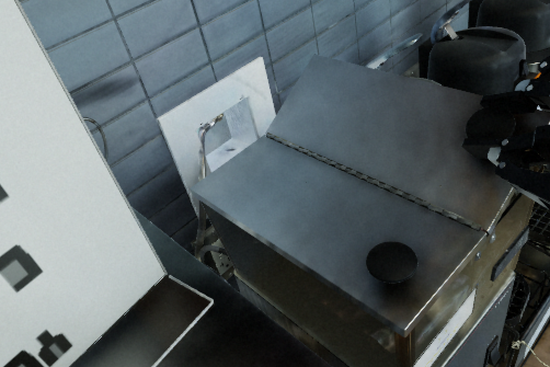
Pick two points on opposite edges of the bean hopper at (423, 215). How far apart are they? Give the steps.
Real size ≈ 28.9 cm
Opposite edges: (282, 105), (505, 279)
Apparent size = √((505 − 282)² + (279 − 105)²) = 283 px
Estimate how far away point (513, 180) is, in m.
0.317
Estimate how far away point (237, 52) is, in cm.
61.7
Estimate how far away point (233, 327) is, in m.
0.274
